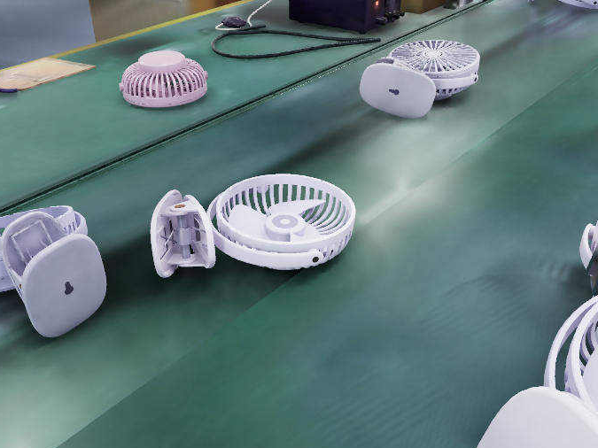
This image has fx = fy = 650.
Q1. Could a parallel gripper set to 8.6 cm close around the pink fan seen at (174, 69)?
A1. no

Q2. Of the pink fan seen at (174, 69) and the white fan seen at (53, 282), which has the smaller depth?
A2. the white fan

Q3. I'd like the distance from the camera to the black cord seen at (351, 42).
A3. about 128.5 cm

